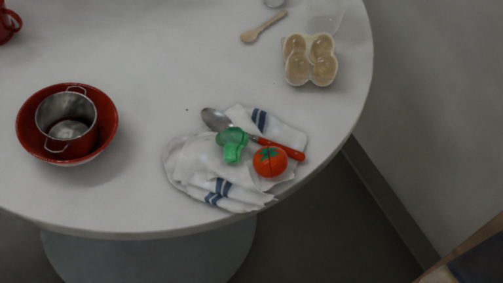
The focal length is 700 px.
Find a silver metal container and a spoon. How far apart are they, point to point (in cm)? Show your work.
Silver metal container: pixel (61, 145), depth ~ 110.3 cm
Spoon: pixel (221, 120), depth ~ 121.5 cm
Difference across the image ~ 25.3 cm
Depth difference = 121.5 - 110.3 = 11.2 cm
Total distance = sqrt(difference across the image**2 + depth difference**2) = sqrt(25.3**2 + 11.2**2) = 27.7 cm
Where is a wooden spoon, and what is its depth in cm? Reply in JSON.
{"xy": [247, 35], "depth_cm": 134.6}
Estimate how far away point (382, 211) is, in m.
2.037
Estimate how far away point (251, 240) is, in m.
1.919
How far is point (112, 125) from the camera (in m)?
1.145
